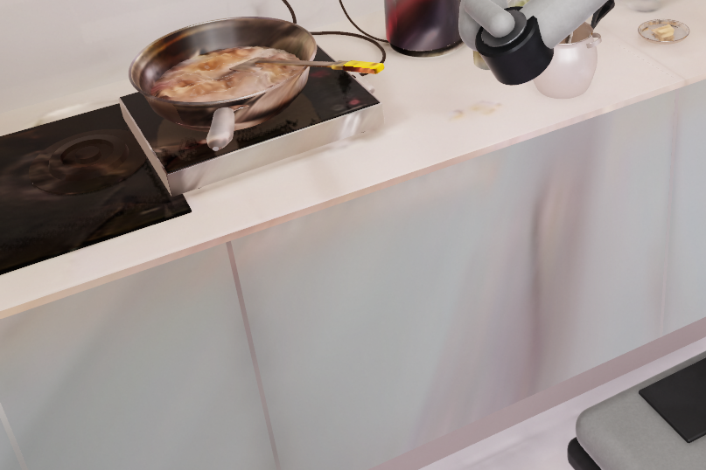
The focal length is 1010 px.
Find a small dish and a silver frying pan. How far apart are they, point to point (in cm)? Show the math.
Small dish: pixel (644, 31), depth ≈ 199.9 cm
Silver frying pan: pixel (206, 52), depth ≈ 181.6 cm
Difference across the image ≈ 82.4 cm
Depth difference = 199.9 - 181.6 = 18.3 cm
Total distance = √(difference across the image² + depth difference²) = √(82.4² + 18.3²) = 84.4 cm
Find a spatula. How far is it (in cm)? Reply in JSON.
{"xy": [366, 67], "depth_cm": 156.1}
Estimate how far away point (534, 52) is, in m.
1.283
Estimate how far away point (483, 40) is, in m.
1.299
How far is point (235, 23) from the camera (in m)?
1.819
